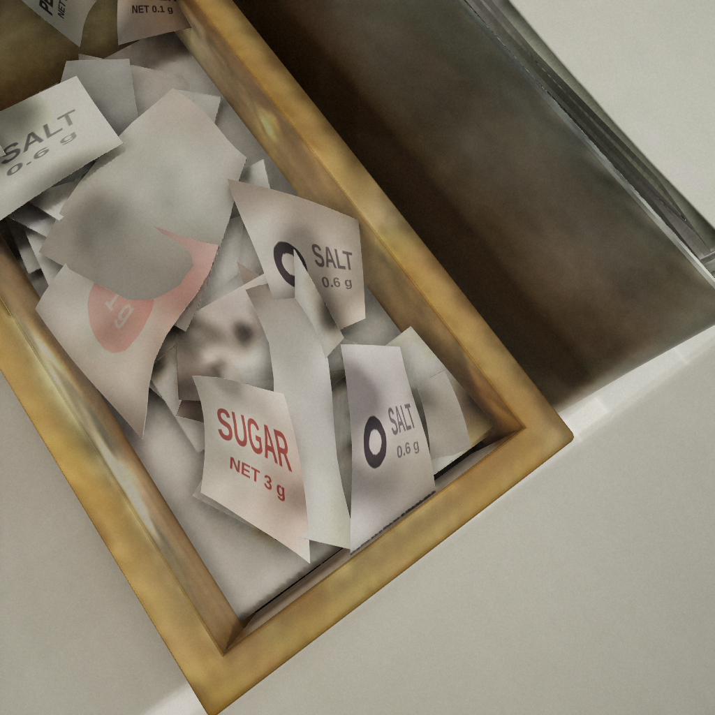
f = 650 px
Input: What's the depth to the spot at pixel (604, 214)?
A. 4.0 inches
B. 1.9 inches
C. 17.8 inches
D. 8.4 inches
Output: A. 4.0 inches
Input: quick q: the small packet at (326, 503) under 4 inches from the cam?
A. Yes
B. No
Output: B. No
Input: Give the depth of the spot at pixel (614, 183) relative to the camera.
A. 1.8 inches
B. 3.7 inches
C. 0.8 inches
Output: B. 3.7 inches
